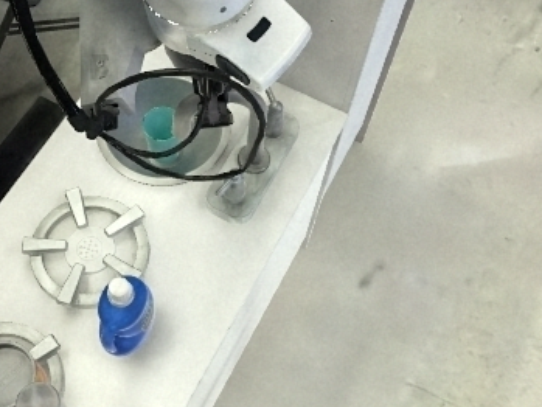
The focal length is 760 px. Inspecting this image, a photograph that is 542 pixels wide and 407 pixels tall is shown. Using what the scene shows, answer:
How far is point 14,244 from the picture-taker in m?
0.840

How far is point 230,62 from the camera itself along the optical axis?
22.08 inches

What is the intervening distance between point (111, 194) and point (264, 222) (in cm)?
18.2

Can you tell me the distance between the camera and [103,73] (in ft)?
1.921

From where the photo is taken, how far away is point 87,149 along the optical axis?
90.0 cm

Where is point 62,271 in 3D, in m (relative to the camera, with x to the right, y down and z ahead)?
(-0.229, 0.074, 0.826)

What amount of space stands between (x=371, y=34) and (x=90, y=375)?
464 millimetres

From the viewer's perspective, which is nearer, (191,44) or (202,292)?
(191,44)

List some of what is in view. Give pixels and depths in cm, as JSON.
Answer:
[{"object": "blue detergent bottle", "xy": [118, 333], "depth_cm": 73.4}]

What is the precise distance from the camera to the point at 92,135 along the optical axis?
563 mm

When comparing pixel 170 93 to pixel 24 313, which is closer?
pixel 24 313

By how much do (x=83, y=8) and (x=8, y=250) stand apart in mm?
343

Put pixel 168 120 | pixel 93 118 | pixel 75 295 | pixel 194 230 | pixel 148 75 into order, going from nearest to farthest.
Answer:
pixel 148 75 < pixel 93 118 < pixel 75 295 < pixel 194 230 < pixel 168 120

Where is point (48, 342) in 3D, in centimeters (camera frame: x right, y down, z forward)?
(-22.7, 14.2, 76.9)

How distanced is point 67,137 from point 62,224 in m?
0.116

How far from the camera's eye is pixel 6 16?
4.225 ft

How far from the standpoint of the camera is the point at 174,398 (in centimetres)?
78.1

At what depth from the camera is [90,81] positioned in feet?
1.920
